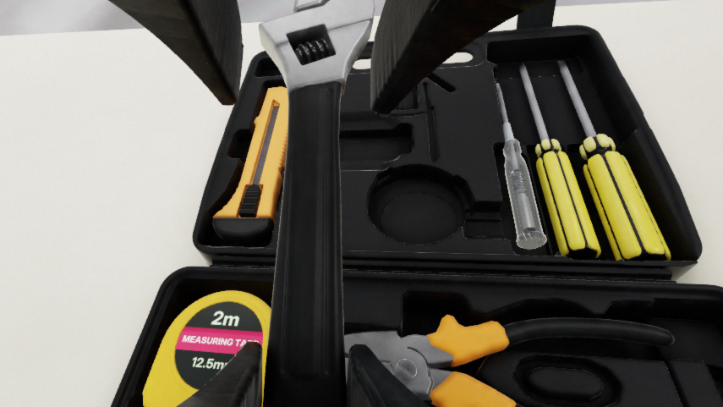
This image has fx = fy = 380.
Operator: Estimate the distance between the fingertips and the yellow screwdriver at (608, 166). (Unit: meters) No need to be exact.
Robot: 0.21
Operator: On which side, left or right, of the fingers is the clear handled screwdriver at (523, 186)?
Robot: right
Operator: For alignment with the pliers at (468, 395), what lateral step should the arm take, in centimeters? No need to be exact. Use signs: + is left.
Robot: -7
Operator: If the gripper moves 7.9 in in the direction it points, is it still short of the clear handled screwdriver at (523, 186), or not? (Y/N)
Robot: N
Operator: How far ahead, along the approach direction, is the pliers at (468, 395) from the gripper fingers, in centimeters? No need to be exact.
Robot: 3
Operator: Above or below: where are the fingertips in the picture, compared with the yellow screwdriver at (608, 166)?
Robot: below
